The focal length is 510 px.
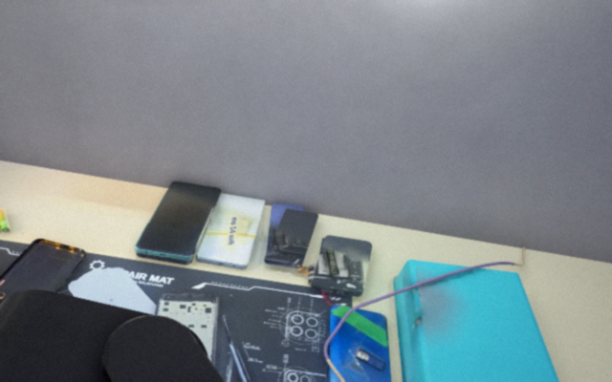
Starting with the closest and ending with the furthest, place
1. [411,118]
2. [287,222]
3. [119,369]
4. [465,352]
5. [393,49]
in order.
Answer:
[119,369] → [465,352] → [393,49] → [411,118] → [287,222]

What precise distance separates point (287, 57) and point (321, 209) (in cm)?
26.0

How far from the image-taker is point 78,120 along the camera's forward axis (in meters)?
0.766

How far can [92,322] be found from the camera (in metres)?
0.250

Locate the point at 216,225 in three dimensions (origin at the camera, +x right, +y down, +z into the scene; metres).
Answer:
(-0.134, 0.052, 0.758)

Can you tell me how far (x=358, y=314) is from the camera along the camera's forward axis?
25.88 inches

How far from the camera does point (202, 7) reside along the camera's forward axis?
2.140 feet

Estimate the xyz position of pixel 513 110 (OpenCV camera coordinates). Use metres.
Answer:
(0.286, -0.112, 0.701)

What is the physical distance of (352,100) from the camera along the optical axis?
71.1 cm

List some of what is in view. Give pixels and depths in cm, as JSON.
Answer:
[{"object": "tweezers", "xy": [234, 350], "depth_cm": 58.2}, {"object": "white phone", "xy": [229, 212], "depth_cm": 78.8}]

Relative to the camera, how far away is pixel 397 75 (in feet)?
2.248

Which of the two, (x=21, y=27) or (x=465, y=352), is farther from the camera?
(x=21, y=27)

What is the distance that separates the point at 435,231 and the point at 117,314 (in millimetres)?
655

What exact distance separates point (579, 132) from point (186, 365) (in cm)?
66.8

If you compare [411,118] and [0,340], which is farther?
[411,118]

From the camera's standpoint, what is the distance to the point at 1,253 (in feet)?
2.165

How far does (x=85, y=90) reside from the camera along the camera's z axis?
0.735m

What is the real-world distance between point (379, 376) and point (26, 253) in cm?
47.3
